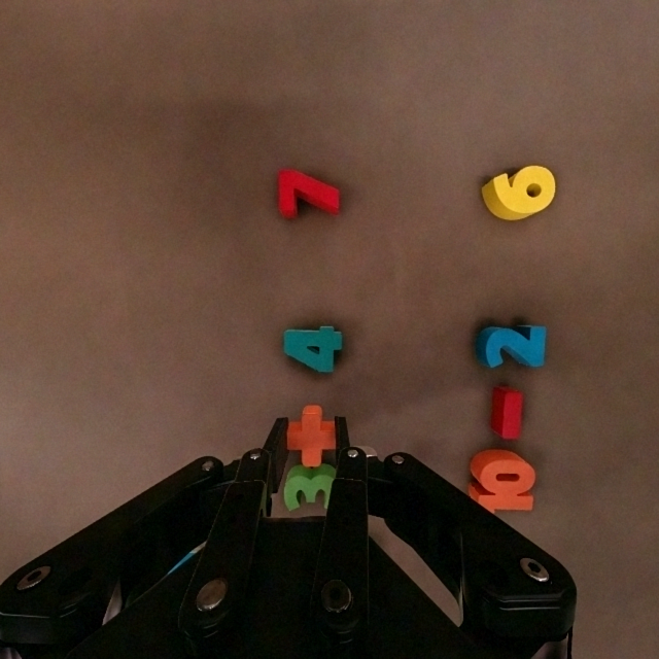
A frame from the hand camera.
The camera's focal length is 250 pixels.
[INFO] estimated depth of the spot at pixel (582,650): 0.192m.
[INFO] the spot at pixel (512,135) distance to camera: 0.161m.
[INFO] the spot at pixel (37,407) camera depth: 0.178m.
